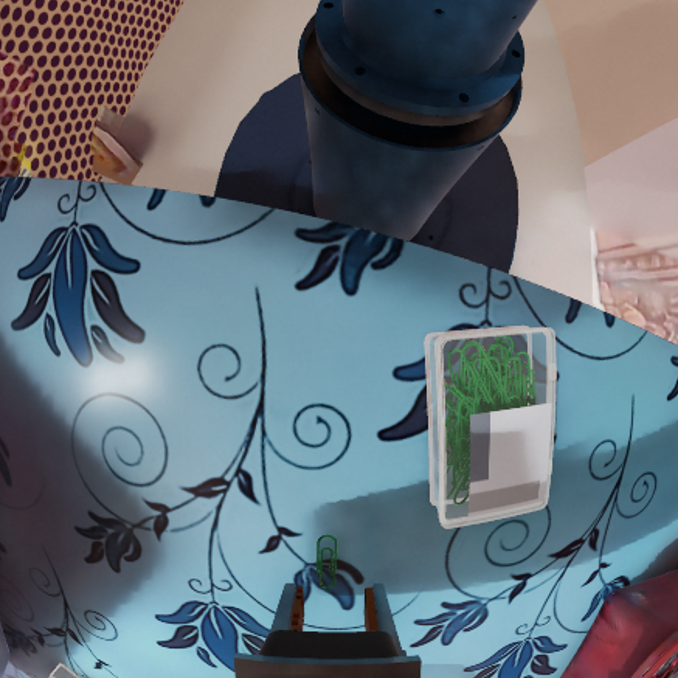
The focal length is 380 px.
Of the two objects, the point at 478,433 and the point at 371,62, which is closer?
the point at 478,433

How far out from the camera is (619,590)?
140 millimetres

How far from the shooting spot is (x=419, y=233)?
577 mm

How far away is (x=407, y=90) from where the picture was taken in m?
0.179

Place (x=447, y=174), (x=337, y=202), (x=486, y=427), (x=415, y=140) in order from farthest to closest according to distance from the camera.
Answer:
(x=337, y=202) → (x=447, y=174) → (x=415, y=140) → (x=486, y=427)

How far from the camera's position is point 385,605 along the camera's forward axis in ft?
0.354

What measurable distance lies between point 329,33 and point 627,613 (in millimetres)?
366

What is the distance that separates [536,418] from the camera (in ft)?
0.377

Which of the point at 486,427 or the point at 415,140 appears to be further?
the point at 415,140

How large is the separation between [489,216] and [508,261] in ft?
0.269

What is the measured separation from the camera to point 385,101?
187 millimetres

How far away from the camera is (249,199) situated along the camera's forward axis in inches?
22.88

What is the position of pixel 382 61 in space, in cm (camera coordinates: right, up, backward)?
(2.4, 15.5, -17.2)

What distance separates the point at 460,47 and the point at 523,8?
39mm

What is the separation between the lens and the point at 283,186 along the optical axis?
58.0cm

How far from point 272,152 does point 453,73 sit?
1.551 ft

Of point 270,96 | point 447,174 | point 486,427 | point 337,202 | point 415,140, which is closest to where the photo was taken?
point 486,427

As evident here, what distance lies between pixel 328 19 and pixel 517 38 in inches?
4.85

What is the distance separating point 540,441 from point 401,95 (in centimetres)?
18.6

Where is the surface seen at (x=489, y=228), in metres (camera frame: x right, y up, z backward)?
(0.252, 0.186, -0.586)

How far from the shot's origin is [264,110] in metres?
0.570

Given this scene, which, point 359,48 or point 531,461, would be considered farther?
point 359,48

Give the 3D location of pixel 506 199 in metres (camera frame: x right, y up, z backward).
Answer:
(0.288, 0.242, -0.583)
